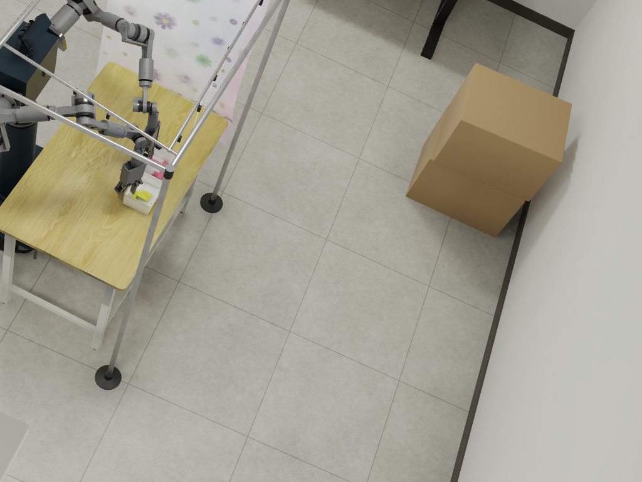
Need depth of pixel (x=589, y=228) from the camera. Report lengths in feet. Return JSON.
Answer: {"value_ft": 15.3}
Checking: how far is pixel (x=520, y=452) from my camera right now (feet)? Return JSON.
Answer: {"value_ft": 14.0}
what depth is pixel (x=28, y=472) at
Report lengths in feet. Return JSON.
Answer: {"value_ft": 14.6}
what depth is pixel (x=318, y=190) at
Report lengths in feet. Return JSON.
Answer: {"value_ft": 18.5}
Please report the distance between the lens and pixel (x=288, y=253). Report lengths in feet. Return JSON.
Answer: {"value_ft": 17.7}
